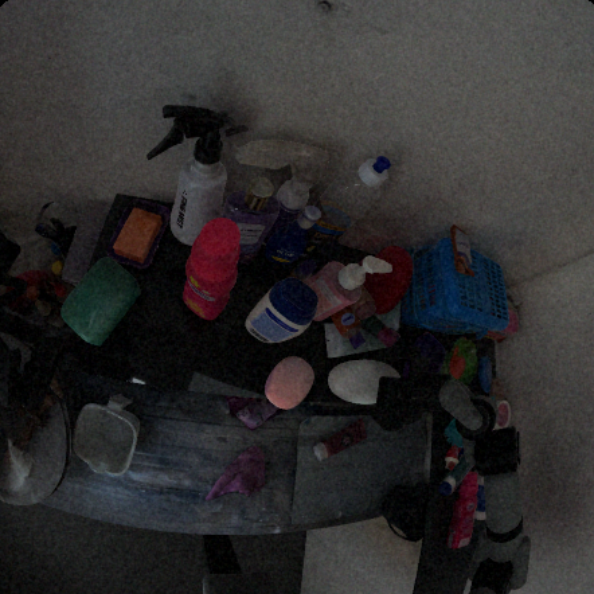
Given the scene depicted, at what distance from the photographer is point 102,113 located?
0.826ft

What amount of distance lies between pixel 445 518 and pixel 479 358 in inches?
16.42

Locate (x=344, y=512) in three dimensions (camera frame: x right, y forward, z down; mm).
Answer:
(138, 665, 623)

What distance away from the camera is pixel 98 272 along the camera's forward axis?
32.4 cm

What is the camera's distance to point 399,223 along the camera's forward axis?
0.47 metres

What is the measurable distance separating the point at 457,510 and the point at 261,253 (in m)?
0.72

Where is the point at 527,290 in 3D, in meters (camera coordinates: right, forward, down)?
(0.618, 0.604, -0.019)

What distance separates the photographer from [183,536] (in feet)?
3.67

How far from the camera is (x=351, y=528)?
40.26 inches

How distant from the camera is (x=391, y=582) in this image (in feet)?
2.25

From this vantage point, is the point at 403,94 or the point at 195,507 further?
the point at 195,507

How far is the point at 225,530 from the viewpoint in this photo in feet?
1.81

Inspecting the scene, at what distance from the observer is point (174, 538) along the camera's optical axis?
1.10m

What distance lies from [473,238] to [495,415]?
338 mm

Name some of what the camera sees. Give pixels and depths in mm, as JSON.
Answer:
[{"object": "blue basket", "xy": [426, 303], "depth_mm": 476}, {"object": "orange soap bar", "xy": [135, 247], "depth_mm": 374}, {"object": "white tub", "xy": [116, 426], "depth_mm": 455}]

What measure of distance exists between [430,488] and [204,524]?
549 mm

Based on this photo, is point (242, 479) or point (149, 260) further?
point (242, 479)

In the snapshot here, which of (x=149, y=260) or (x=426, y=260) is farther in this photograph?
(x=426, y=260)
